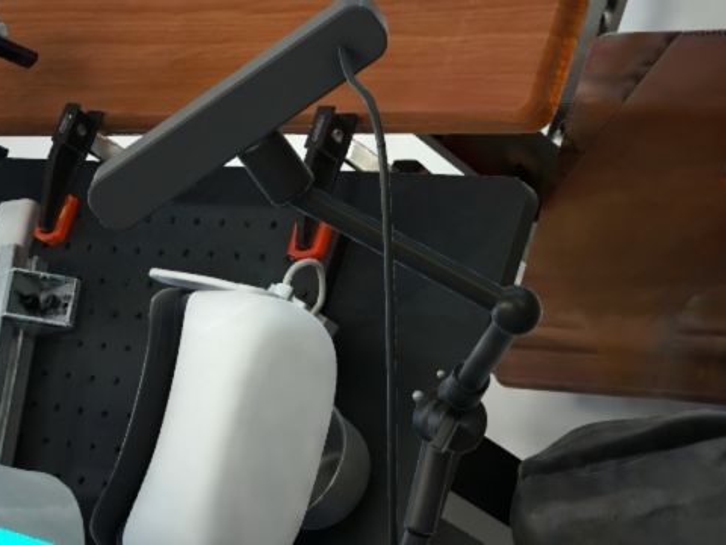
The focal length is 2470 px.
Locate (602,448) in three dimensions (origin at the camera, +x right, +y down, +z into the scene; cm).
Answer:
(19.3, 14.2, 198.8)

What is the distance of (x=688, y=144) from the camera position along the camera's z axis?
8.071 ft

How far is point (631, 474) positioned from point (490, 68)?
0.440 metres

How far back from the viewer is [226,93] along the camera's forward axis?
4.035ft

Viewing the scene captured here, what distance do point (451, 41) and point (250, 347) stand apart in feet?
1.033

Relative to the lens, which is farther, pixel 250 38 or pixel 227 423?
pixel 250 38

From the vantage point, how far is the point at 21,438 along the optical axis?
1820 mm

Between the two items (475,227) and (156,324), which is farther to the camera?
(475,227)

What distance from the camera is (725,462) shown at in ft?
6.511

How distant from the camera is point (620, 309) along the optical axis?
2.424 m

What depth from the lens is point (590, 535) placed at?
1961mm

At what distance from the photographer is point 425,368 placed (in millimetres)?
1624

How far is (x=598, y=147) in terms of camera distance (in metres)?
2.531

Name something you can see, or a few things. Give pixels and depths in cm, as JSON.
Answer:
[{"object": "headset", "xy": [180, 476], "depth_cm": 150.0}]

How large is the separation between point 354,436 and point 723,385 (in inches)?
31.32

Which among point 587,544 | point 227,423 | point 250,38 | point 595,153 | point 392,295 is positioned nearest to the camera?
point 392,295

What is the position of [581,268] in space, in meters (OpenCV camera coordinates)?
(0.219, -0.004, 2.476)

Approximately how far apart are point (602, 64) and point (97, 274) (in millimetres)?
887
